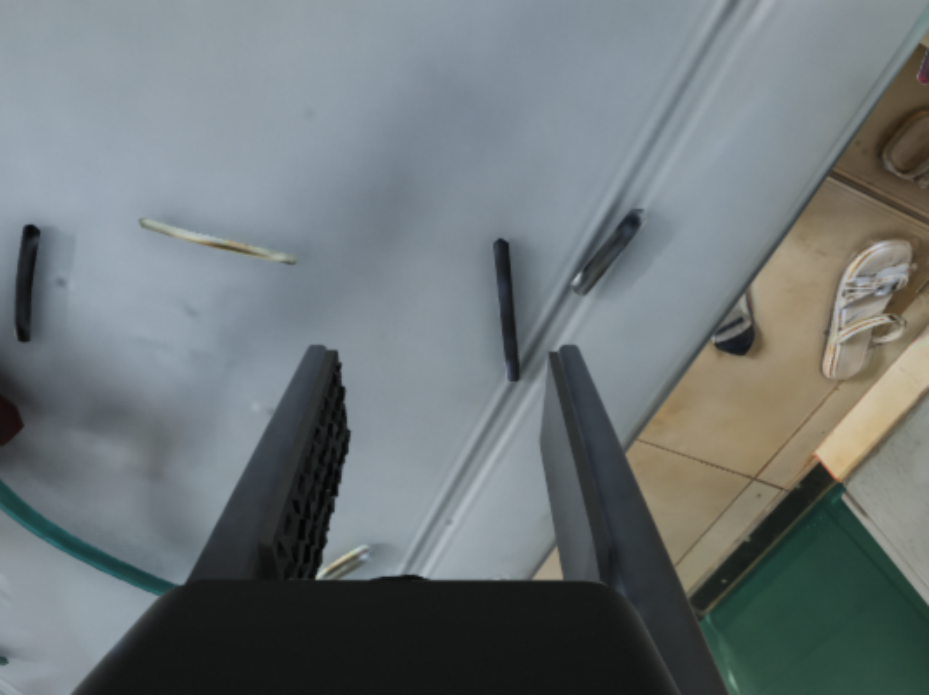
Question: how far forward must the claw go to be level with the dark offcut at pixel column 617, row 239
[1] 5.1cm
[2] 2.3cm
[3] 3.4cm
[4] 7.6cm
Answer: 1

Question: Along the tool's pointing axis, how far past the tip is the short black rod at pixel column 508, row 302?
[1] 13.9cm
[2] 7.0cm
[3] 9.9cm
[4] 5.0cm
Answer: 4

Question: Looking at the image, is the short black offcut at pixel column 30, row 239 situated on the gripper's left or right?
[1] right
[2] left
Answer: 2

Question: 10cm forward along the gripper axis — would that still leave it short of the short black offcut at pixel column 30, row 239?
[1] No
[2] Yes
Answer: 1

Question: Determine whether the thin cream strip at pixel column 190, row 237 is positioned to the right of the gripper in the frame.
[1] Yes
[2] No
Answer: 2

